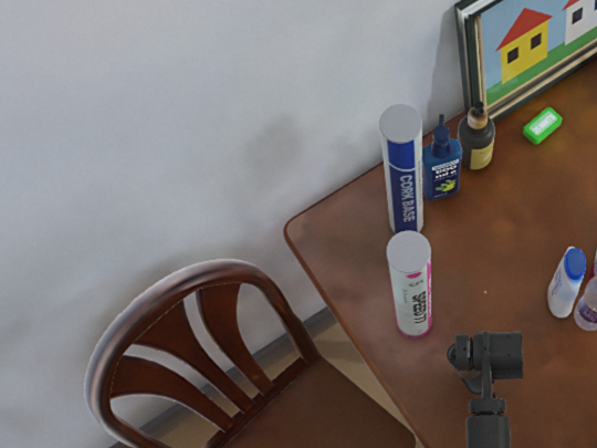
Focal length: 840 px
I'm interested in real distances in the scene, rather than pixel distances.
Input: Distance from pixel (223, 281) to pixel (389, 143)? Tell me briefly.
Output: ~0.42 m
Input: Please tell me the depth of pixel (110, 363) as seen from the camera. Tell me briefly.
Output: 1.51 m from the camera.
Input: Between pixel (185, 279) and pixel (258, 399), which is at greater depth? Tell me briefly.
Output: Pixel (258, 399).
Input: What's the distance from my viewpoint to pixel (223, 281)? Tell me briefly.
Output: Somewhere near 1.58 m.
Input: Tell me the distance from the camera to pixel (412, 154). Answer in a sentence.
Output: It's roughly 1.41 m from the lens.
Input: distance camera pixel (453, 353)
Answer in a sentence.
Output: Its depth is about 1.30 m.
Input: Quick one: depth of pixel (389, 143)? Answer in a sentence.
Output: It's roughly 1.38 m from the lens.
